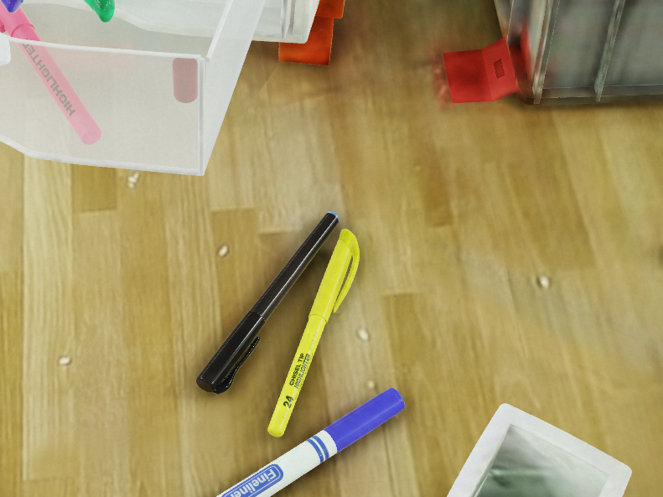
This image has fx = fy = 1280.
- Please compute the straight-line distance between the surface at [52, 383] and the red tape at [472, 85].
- Around 336mm.
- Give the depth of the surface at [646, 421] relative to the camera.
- Around 700mm.
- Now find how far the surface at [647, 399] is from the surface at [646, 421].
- Around 14mm.
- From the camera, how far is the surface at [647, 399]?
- Around 709mm.
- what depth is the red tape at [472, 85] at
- Around 837mm.
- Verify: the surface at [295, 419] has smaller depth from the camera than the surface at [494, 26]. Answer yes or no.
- Yes.
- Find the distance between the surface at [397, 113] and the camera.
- Around 818mm.
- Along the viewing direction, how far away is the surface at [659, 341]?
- Around 731mm.
